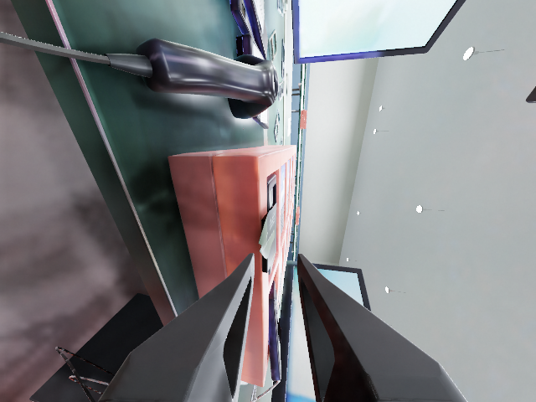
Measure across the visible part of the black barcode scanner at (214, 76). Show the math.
Physical size ≈ 13.2 cm
Opposite edges: (135, 52), (277, 96)
Size in the image = √((277 - 135)² + (96 - 52)²) = 149 px
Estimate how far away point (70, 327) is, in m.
0.639
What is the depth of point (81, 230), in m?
0.654
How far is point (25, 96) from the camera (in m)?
0.505
